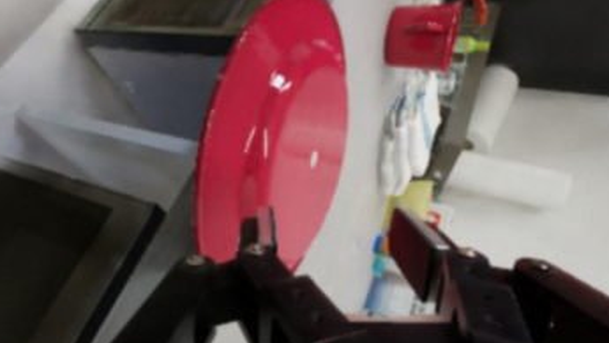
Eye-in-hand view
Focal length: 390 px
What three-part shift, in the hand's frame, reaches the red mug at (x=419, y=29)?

right by 16.8 centimeters, then up by 9.2 centimeters, then forward by 35.5 centimeters

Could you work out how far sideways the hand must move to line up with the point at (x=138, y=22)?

left by 18.4 centimeters

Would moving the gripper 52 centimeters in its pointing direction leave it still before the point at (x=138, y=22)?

no

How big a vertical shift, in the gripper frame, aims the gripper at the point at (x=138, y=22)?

up by 10.2 centimeters

